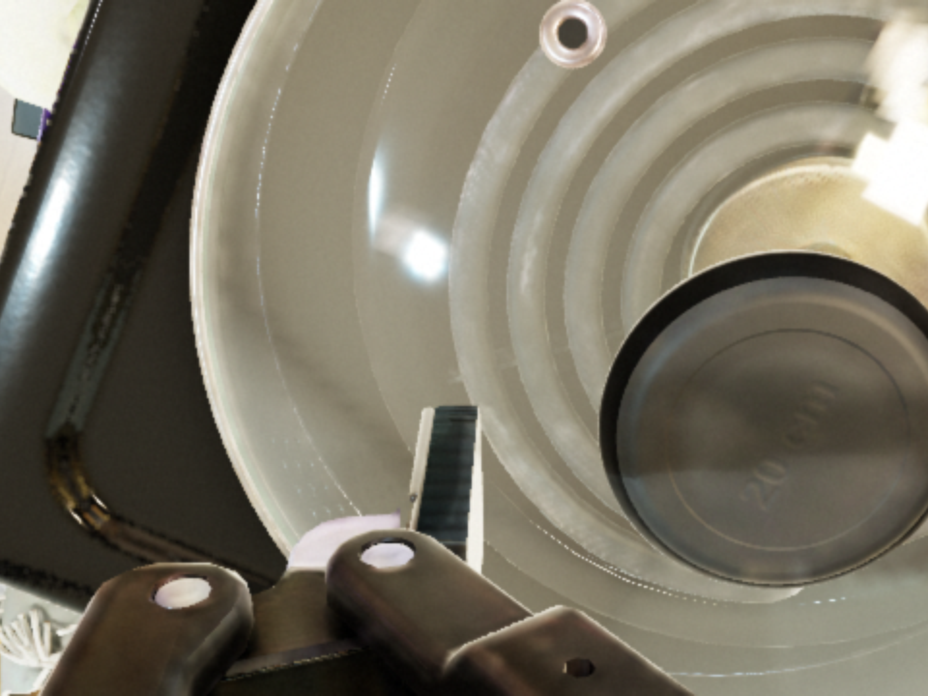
[request] Would you say the spot at x=20, y=289 is left or right of the gripper?
A: right
B: left
[reply] B
[request] to get to the spot at x=209, y=464, which way does the gripper go and how far on each axis
A: left by 0.11 m; up by 0.04 m; forward by 0.09 m
B: right by 0.11 m; down by 0.04 m; forward by 0.09 m
C: left by 0.11 m; down by 0.04 m; forward by 0.09 m
D: right by 0.11 m; up by 0.04 m; forward by 0.09 m
[reply] C
[request] If we only count the gripper's forward direction, how far is the spot at x=66, y=544 from the fingertips?
A: 0.16 m
B: 0.08 m
[reply] B
[request] what correction lines the end effector up with the spot at x=66, y=544? horizontal and vertical
A: left by 0.14 m; down by 0.06 m
B: left by 0.14 m; up by 0.06 m
C: right by 0.14 m; up by 0.06 m
D: right by 0.14 m; down by 0.06 m
[reply] A
[request] Compute the depth of the spot at x=20, y=289 in camera coordinates.
A: 0.16 m
B: 0.25 m
C: 0.10 m
[reply] B
